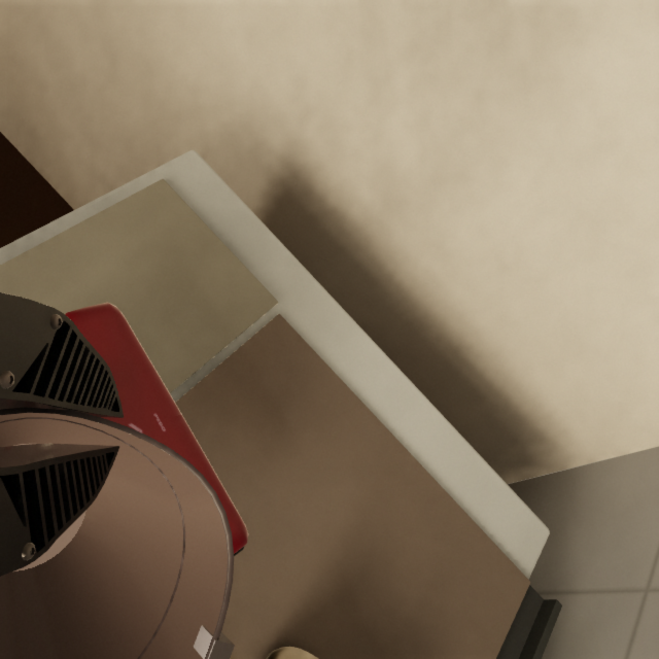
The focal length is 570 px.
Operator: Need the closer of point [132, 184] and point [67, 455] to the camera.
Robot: point [67, 455]
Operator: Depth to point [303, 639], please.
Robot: 21.1 inches
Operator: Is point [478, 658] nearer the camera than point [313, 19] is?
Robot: yep
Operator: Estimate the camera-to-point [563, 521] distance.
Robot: 33.6 inches
